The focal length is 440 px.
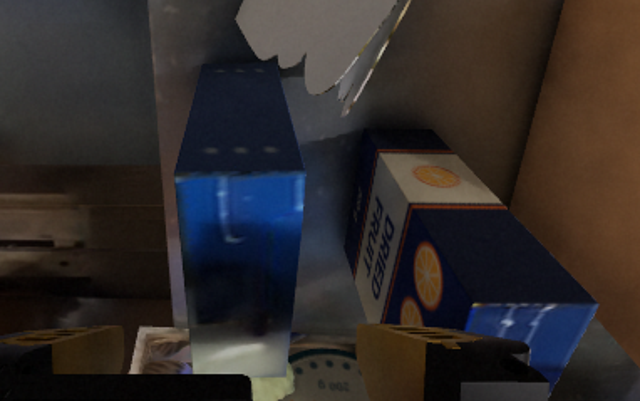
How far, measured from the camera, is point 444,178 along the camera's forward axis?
0.891 feet

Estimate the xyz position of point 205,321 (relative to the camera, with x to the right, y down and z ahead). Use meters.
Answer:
(-0.054, 0.055, 0.199)

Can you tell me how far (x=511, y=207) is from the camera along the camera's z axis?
1.228 feet

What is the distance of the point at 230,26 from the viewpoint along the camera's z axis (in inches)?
10.59

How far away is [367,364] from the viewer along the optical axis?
171mm

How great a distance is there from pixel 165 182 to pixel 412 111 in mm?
189

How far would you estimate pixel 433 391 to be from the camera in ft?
0.397

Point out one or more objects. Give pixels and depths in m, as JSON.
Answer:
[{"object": "blue carton", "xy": [237, 203], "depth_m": 0.168}]

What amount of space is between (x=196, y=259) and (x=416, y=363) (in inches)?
3.66

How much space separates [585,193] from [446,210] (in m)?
0.108

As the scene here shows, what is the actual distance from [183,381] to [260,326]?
11.9 cm

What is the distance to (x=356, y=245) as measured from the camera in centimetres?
34.5

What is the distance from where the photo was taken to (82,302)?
1.985 ft

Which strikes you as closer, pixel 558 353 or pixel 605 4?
pixel 558 353

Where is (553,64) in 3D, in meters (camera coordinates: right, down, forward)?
(0.147, -0.090, 0.312)

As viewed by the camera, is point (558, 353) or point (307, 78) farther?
point (558, 353)

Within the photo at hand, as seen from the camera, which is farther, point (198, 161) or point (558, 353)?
point (558, 353)

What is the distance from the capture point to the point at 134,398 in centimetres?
8.2
